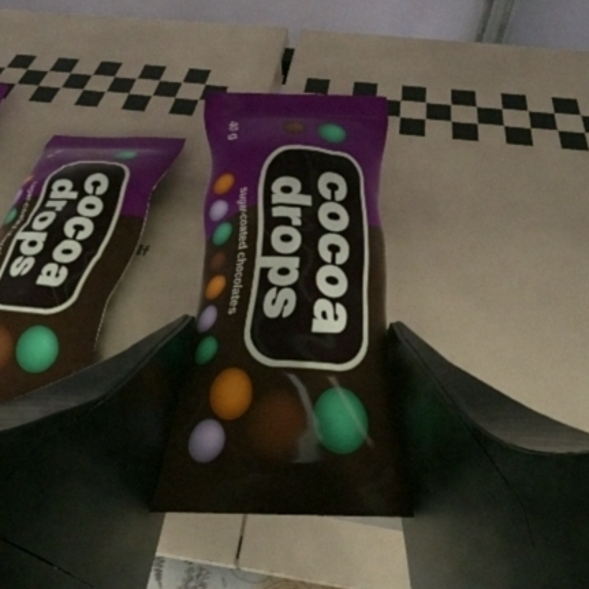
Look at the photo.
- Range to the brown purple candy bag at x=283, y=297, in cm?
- 14.1 centimetres.
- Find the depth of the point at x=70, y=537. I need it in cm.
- 8.3 centimetres.
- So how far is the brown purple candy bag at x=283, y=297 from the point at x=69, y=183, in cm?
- 11.7 centimetres.
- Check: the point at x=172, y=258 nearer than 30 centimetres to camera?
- Yep.
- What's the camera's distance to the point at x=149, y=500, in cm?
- 11.9 centimetres.
